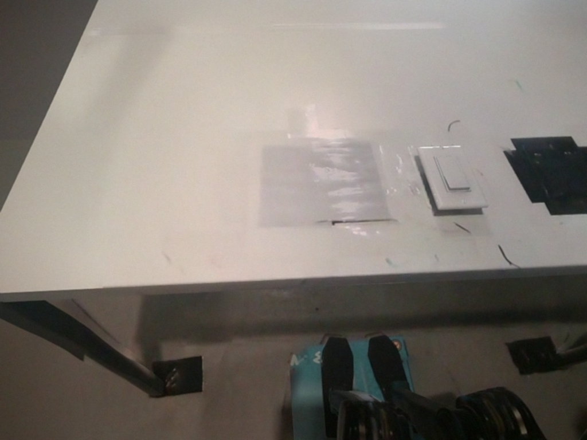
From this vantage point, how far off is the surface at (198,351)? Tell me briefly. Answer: Depth: 114.7cm.
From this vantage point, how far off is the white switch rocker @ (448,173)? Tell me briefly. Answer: Depth: 51.9cm.
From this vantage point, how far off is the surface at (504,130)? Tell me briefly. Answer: Depth: 61.6cm.
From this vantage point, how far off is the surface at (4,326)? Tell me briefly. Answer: Depth: 117.6cm.
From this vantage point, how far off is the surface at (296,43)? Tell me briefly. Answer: Depth: 74.8cm.
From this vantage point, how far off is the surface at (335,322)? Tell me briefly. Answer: Depth: 120.9cm.
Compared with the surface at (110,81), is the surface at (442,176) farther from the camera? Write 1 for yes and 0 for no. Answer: 0
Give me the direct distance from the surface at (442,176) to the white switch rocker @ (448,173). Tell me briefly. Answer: approx 1.0cm
